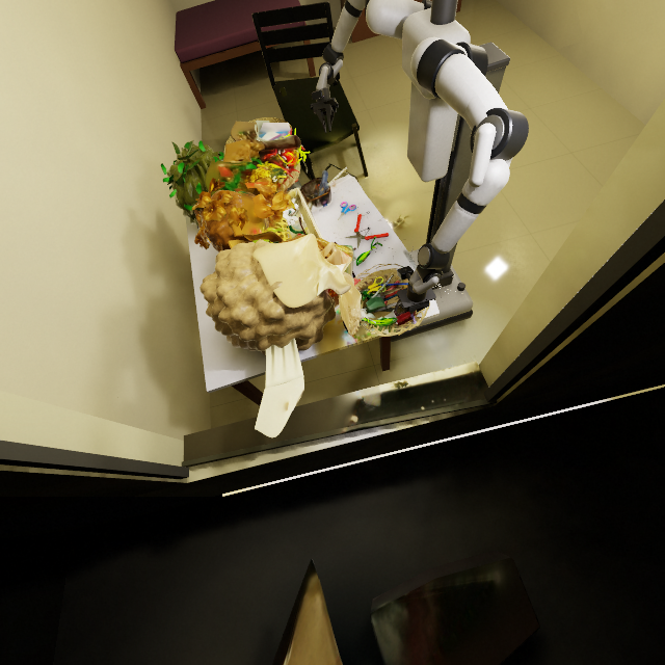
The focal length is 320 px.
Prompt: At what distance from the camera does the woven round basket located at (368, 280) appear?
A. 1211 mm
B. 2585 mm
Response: A

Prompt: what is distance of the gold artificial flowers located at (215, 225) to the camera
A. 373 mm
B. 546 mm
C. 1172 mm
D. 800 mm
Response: C

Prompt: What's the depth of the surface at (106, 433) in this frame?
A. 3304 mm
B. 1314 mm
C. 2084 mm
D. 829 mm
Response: D

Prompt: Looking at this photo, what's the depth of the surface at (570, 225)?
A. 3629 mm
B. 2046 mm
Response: B

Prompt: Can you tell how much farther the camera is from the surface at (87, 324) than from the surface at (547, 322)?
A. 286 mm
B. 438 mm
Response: B

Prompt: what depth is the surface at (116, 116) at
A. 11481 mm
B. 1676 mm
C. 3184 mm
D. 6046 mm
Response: B

